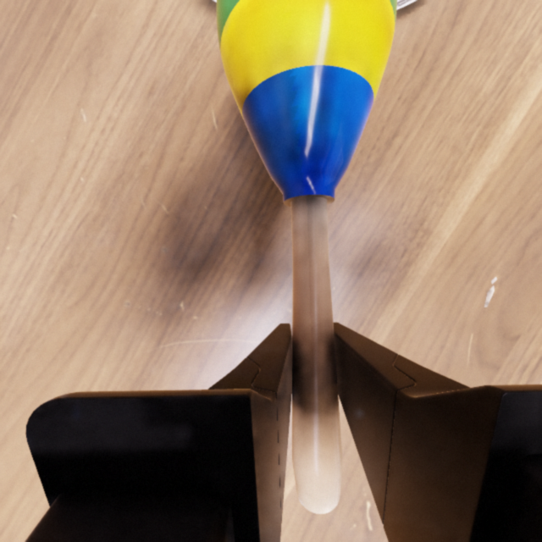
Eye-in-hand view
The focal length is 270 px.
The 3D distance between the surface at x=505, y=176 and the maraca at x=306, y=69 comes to 185 millimeters.
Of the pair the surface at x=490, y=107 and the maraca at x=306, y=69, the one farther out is the surface at x=490, y=107.
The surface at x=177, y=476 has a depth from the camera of 35 millimeters.
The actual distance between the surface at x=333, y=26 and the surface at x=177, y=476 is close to 97 millimeters.
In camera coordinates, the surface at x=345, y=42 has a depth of 68 millimeters.
